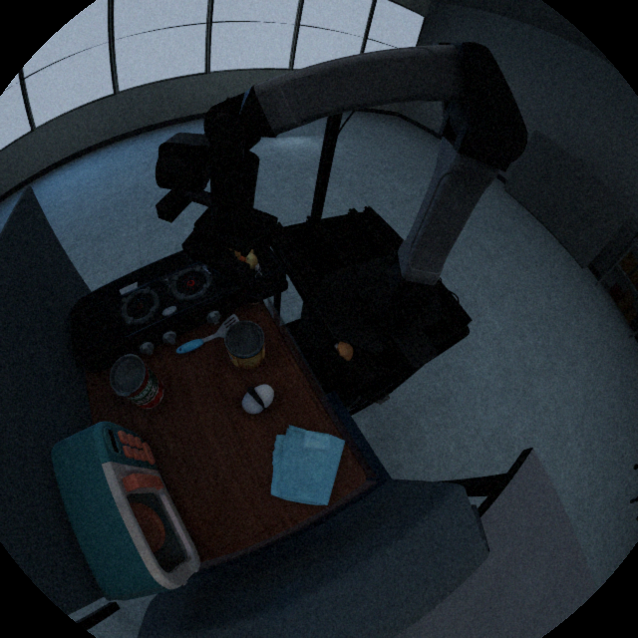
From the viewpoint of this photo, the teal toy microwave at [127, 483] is 20.9 cm away.
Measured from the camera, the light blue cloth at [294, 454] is 37.2 cm away.
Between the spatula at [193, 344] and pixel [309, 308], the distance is 25.3 cm.
